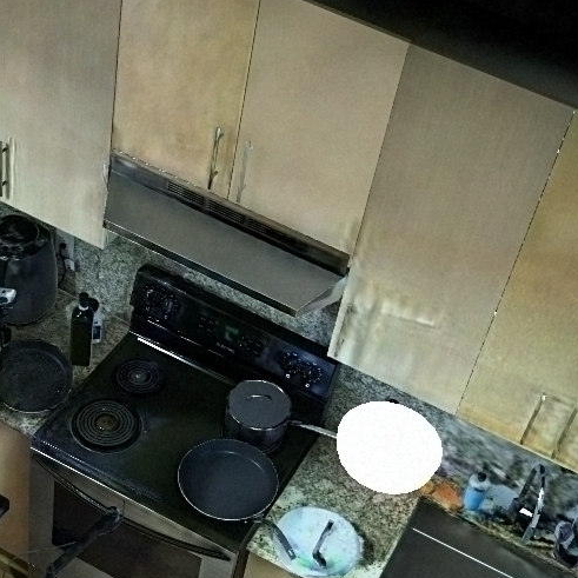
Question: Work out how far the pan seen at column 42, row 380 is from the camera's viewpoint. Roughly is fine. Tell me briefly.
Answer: 13 ft from the camera.

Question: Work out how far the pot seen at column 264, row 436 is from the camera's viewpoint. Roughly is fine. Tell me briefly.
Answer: 12 ft from the camera.

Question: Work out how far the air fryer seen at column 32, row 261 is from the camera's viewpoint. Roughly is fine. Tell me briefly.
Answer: 13 ft from the camera.

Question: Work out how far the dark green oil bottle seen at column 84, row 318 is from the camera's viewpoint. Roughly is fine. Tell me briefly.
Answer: 13 ft from the camera.

